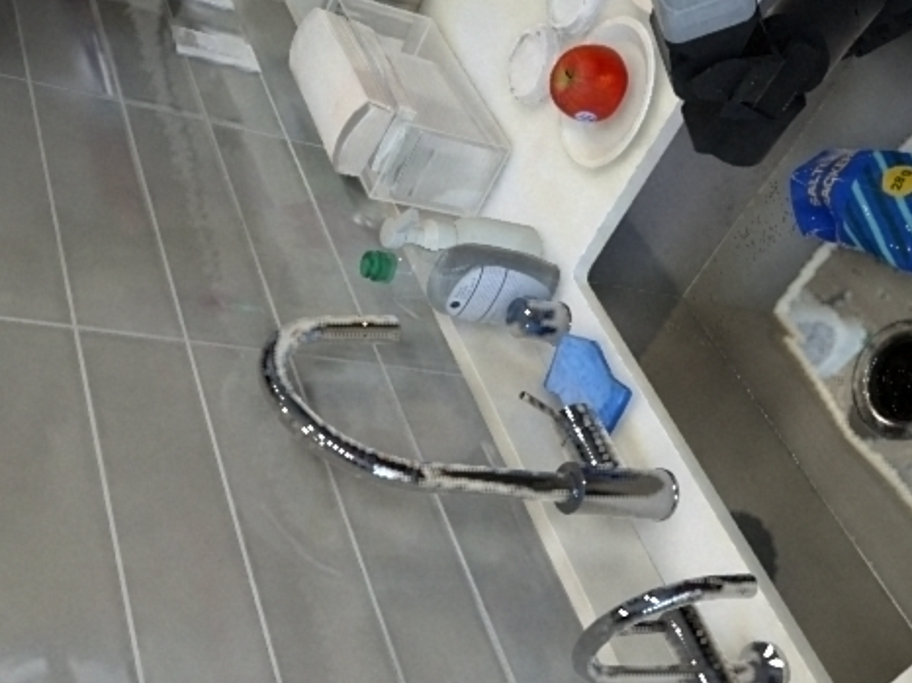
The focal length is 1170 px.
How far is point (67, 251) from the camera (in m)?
1.100
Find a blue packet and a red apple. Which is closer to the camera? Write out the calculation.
Blue packet: at (907, 226), depth ≈ 103.9 cm
Red apple: at (582, 85), depth ≈ 115.8 cm
Compare the depths: 103.9 < 115.8
Closer to the camera: blue packet
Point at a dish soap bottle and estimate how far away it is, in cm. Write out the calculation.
Position in the image: (427, 276)
Opposite edges: (467, 318), (480, 244)
Size in pixels = √((480 - 467)² + (318 - 244)²) = 75 px
Physical size ≈ 8.1 cm
Depth = focal length · physical size / size in pixels = 1170 · 8.1 / 75 = 126.4 cm
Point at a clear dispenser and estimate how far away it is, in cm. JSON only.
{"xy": [455, 114], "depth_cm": 136.1}
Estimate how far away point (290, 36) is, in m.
1.650
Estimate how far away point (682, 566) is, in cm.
107.6
